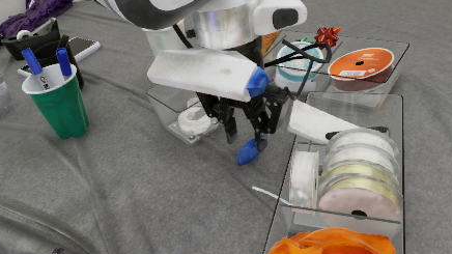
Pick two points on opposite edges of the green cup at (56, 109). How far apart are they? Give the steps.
Physical size ≈ 13.7 cm
Endpoints: (46, 67), (64, 139)
Size in pixels = sqrt((64 - 46)^2 + (139 - 67)^2) = 74 px
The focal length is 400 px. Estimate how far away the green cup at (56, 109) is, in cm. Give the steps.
Distance from the camera = focal length * physical size / size in pixels = 400 * 13.7 / 74 = 74.1 cm
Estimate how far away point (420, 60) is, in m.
0.702
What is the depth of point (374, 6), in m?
0.899
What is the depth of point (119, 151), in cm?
68.4
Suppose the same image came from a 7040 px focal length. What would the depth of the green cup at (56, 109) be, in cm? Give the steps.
Distance from the camera = focal length * physical size / size in pixels = 7040 * 13.7 / 74 = 1303.4 cm
